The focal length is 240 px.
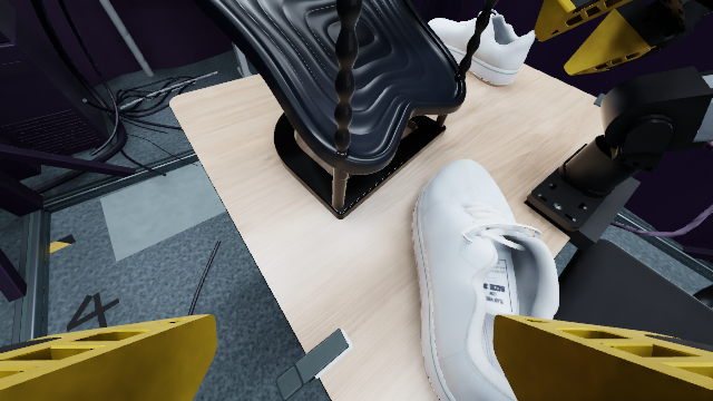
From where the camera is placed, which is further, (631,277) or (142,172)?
(142,172)

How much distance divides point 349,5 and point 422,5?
150.0 cm

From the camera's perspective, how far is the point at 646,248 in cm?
103.1

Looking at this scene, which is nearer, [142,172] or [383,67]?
[383,67]

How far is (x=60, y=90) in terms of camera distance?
3.089 ft

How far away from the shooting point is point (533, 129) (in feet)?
1.511

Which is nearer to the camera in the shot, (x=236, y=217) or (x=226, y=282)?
(x=236, y=217)

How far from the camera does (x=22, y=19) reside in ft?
3.178

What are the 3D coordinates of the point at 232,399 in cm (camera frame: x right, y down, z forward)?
(-34.0, 54.4, 64.9)

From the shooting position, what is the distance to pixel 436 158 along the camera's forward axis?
0.393 metres

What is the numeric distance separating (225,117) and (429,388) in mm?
476

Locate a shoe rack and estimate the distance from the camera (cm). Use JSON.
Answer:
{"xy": [344, 75], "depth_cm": 16.9}

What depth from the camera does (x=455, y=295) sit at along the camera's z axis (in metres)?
0.190

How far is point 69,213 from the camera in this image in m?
0.932

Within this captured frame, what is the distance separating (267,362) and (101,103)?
1489mm

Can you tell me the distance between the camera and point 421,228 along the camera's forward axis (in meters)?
0.273

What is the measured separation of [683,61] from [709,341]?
3.677 feet

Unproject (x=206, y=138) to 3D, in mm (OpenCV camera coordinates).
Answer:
(-241, -99, 381)
